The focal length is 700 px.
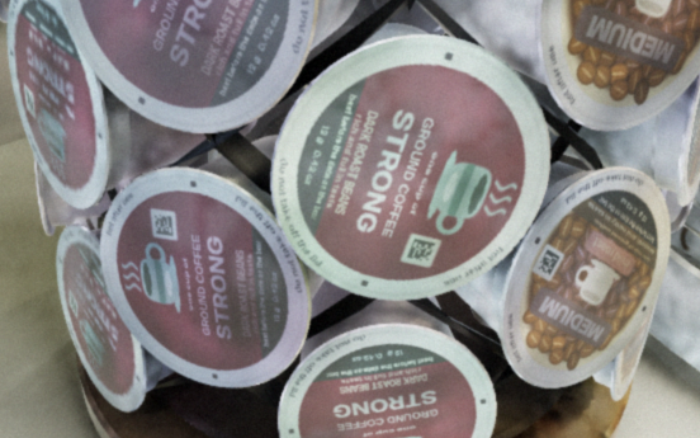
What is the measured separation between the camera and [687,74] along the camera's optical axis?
0.443 ft

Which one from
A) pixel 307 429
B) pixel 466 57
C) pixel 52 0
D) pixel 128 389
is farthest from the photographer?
pixel 128 389

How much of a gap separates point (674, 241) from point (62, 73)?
0.713ft

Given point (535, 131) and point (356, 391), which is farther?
point (356, 391)

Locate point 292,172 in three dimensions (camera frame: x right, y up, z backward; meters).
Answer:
(-0.010, 0.008, -0.123)

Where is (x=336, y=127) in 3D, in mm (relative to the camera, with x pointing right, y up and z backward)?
(-2, 16, -120)

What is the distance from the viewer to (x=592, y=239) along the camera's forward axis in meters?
0.146

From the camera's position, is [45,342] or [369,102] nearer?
[369,102]

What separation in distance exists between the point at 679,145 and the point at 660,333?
0.398ft

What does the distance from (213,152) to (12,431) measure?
0.355 ft

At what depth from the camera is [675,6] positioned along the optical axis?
0.125 meters

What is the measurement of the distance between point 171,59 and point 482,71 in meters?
0.053

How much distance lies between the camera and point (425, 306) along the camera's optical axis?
0.157 meters

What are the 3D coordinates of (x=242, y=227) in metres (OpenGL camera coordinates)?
(-0.021, -0.002, -0.137)

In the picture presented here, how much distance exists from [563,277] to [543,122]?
39 millimetres

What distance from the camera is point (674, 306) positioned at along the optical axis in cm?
24.6

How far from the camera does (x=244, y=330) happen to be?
0.482ft

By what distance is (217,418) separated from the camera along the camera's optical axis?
0.669 feet

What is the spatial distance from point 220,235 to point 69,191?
0.044 metres

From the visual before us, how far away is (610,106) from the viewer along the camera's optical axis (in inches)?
5.02

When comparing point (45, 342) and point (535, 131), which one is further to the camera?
point (45, 342)

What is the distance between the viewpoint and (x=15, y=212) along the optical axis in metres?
0.329

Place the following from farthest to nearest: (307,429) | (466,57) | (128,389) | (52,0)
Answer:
(128,389)
(307,429)
(52,0)
(466,57)
